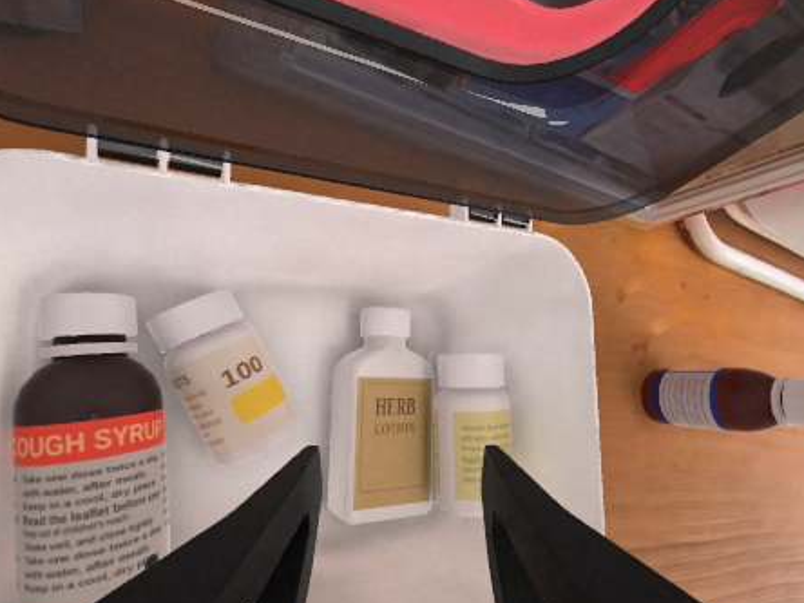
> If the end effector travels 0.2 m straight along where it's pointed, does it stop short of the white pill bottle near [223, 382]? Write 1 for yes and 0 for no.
0
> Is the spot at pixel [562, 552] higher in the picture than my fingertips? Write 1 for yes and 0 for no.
0.
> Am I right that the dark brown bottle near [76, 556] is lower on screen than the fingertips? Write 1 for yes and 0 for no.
1.
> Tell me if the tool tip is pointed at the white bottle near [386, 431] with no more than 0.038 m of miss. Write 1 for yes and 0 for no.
0
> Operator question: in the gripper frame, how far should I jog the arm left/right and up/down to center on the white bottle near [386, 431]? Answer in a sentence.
It's 0.010 m left and 0.066 m down in the gripper's frame.
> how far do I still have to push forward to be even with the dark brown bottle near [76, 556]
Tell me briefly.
The dark brown bottle near [76, 556]: 0.021 m.
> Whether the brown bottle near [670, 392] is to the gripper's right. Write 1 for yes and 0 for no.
1
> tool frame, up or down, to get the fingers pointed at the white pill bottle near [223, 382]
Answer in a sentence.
It's down.
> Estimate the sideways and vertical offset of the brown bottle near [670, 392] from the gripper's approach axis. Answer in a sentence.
Move 0.196 m right and 0.119 m down.
